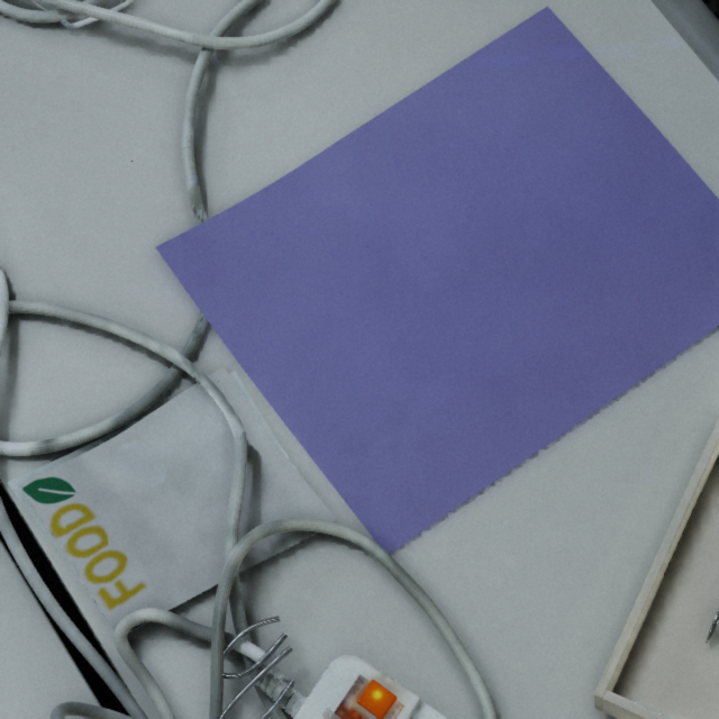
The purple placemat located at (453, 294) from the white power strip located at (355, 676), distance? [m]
0.28
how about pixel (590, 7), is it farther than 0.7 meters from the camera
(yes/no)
yes
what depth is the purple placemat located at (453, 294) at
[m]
1.46
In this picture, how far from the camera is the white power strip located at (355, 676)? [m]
1.31
